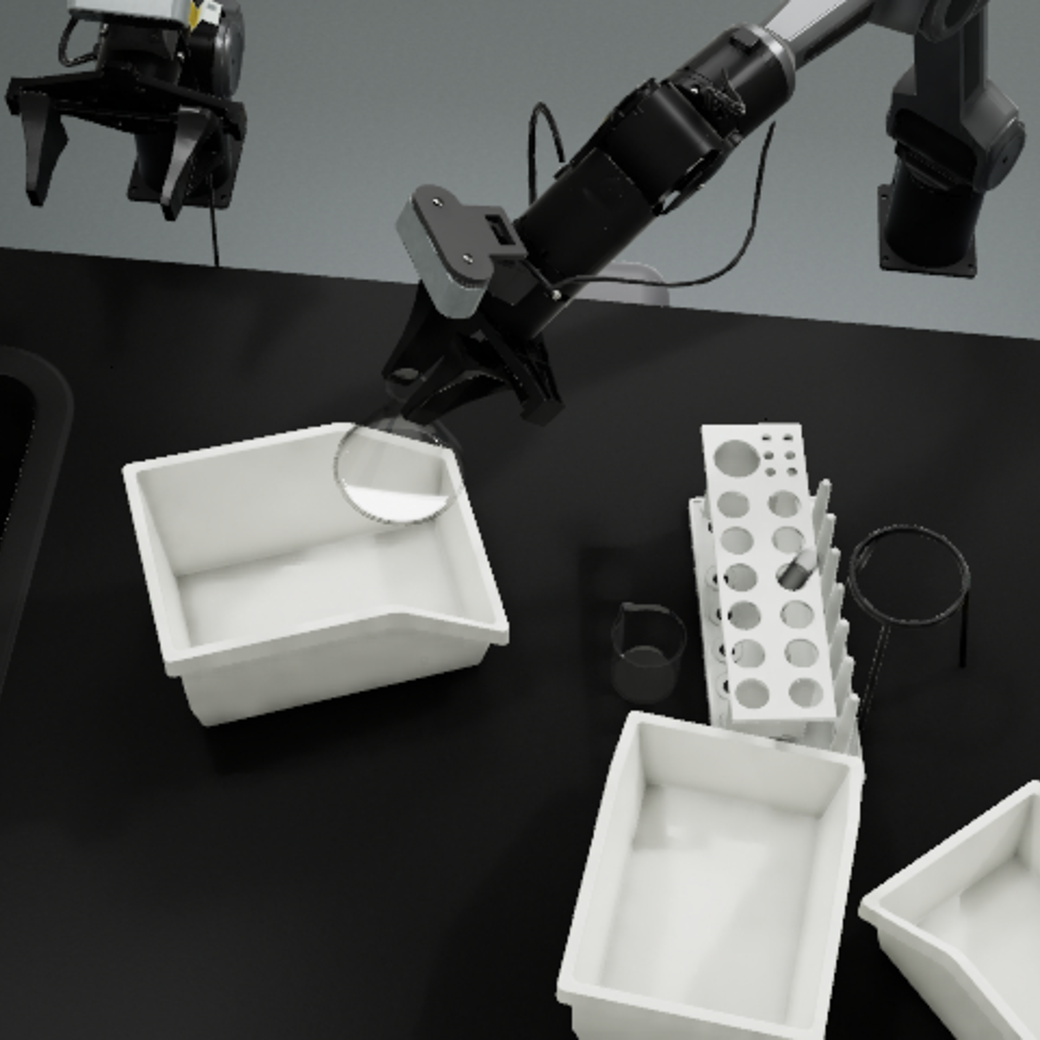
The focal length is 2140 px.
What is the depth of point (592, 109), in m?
2.80
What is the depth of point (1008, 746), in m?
1.49
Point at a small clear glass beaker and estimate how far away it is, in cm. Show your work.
Pixel: (640, 629)
Edge pixels: (648, 605), (648, 704)
Span in pixels = 704 − 605 = 99 px
Physical span ≈ 6.9 cm
Depth = focal length × physical span / span in pixels = 2140 × 6.9 / 99 = 149.2 cm
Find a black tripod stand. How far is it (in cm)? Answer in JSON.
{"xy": [865, 605], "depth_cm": 140.0}
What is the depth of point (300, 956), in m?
1.35
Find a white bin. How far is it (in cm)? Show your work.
Pixel: (659, 915)
Edge pixels: (585, 870), (842, 922)
Span in pixels = √((842 − 585)² + (922 − 870)²) = 262 px
Physical span ≈ 15.6 cm
Depth = focal length × physical span / span in pixels = 2140 × 15.6 / 262 = 127.4 cm
